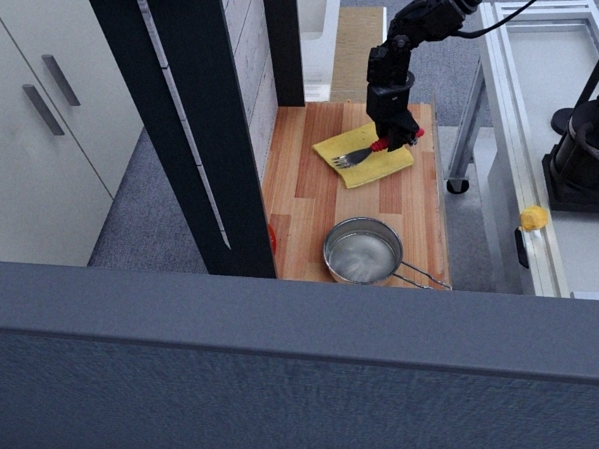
Prompt: Of the silver pot at pixel x=378, y=253 and the spot at x=25, y=10, which has the smaller depth? Tell me briefly.
Response: The silver pot at pixel x=378, y=253, I think.

Prompt: Estimate how far from the lens the fork at pixel x=355, y=158 is. Tell me briefly.
Response: Roughly 0.686 m.

Prompt: If you measured straight from the silver pot at pixel x=378, y=253 to the spot at x=220, y=139 with a ruler, what would you get? Tell me briefly.
Response: The distance is about 0.300 m.

Prompt: How far are the fork at pixel x=355, y=158 and the spot at x=412, y=436 from each other? Tell me briefly.
Response: It's about 0.364 m.

Prompt: how far is it the spot at x=25, y=10 to the spot at x=423, y=122
Tell me briefly.
Response: About 0.851 m.

Prompt: How far off is the spot at x=491, y=332 from whoever took this picture? Tell me briefly.
Response: Somewhere near 0.322 m.

